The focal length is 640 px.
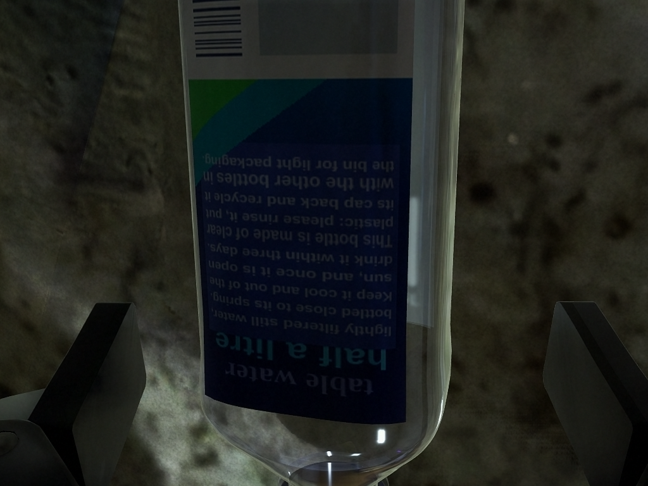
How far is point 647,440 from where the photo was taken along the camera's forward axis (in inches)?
3.81

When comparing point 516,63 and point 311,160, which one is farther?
point 516,63

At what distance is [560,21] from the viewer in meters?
0.163

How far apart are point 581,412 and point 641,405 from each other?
18 mm

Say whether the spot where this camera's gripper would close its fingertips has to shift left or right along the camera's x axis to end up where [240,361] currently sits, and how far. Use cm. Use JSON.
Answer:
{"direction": "left", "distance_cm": 2.3}

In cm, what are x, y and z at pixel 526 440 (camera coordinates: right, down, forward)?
(6.2, 6.1, 19.5)

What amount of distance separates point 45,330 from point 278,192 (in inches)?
5.77

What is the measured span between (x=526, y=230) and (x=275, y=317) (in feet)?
0.266

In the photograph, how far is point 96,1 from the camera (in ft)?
0.642

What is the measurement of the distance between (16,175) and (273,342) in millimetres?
133

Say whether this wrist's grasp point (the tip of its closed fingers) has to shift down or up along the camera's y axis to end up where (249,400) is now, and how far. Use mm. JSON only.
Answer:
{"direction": "down", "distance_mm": 21}

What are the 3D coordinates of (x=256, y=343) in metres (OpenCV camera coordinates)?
(-0.015, 0.022, 0.141)

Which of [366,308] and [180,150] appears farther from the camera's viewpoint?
[180,150]

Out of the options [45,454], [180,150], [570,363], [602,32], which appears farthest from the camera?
[180,150]

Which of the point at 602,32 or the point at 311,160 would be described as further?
the point at 602,32

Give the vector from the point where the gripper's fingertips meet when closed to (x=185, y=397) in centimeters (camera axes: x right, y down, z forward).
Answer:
(-5.3, 4.0, 7.9)

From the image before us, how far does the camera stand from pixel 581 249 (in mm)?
176

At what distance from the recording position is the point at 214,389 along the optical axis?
0.149 m

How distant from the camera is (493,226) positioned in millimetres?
181

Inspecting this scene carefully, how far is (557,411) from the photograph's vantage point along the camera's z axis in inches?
5.08

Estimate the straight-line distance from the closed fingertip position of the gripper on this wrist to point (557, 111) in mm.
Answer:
79

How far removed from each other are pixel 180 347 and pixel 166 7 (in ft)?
0.363

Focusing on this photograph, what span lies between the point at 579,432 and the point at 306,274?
6.0cm

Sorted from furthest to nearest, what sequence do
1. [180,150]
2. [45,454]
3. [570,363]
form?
[180,150], [570,363], [45,454]

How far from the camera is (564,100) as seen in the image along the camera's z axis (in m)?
0.168

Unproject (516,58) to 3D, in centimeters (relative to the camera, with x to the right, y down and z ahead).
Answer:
(5.1, -4.9, 16.8)

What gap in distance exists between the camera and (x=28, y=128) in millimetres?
214
